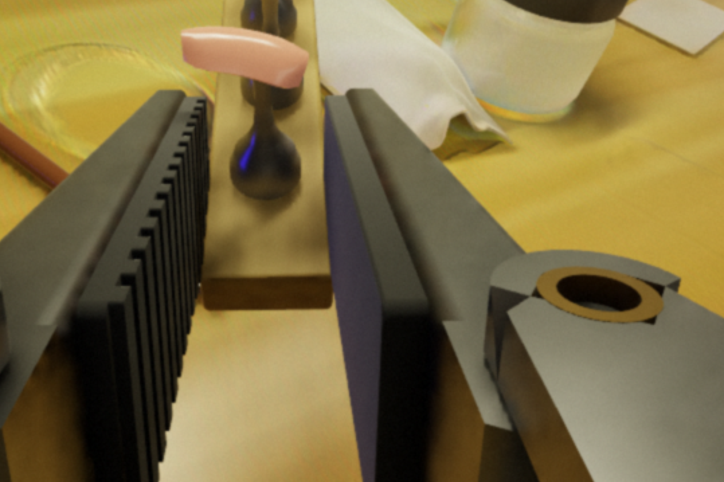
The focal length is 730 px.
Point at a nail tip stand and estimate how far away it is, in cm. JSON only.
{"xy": [272, 169], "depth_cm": 10.3}
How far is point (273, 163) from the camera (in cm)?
10.2
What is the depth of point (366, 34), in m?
0.25
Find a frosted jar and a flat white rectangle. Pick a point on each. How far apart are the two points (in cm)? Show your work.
Frosted jar: at (493, 61), depth ~ 25.0 cm
Flat white rectangle: at (657, 14), depth ~ 33.4 cm
Difference across the image ~ 10.5 cm
Depth difference = 33.4 - 25.0 = 8.4 cm
Straight-line distance = sqrt(difference across the image**2 + depth difference**2) = sqrt(10.5**2 + 8.4**2) = 13.4 cm
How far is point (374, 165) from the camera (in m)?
0.07
